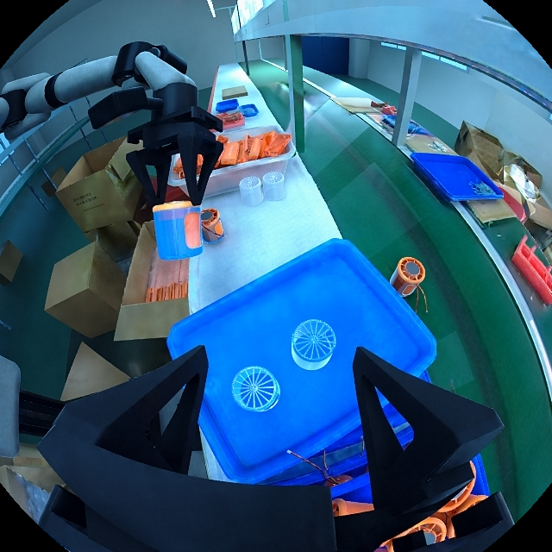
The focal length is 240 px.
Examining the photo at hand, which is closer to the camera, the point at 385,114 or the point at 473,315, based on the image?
the point at 473,315

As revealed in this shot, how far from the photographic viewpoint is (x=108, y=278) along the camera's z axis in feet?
3.67

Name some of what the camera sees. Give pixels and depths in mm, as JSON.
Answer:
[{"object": "clear housing", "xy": [316, 365], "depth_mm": 277}]

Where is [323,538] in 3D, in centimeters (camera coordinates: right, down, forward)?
(0.8, 4.3, 2.1)

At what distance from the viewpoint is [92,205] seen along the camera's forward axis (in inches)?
40.37

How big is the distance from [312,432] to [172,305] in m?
0.70

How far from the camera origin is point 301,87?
536 mm

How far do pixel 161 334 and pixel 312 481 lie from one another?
690 mm

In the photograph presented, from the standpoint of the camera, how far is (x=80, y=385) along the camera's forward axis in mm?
1023

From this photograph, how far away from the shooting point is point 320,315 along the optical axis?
34.8cm

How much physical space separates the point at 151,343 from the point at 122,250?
0.67 metres

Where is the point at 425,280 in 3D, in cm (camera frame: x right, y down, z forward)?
(31.9, 1.0, 43.8)

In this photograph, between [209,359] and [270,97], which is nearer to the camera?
[209,359]

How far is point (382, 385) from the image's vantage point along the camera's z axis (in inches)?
3.02

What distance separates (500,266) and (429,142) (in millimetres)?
664

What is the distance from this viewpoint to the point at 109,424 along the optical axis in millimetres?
40

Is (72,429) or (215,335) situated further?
(215,335)

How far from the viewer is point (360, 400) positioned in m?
0.10
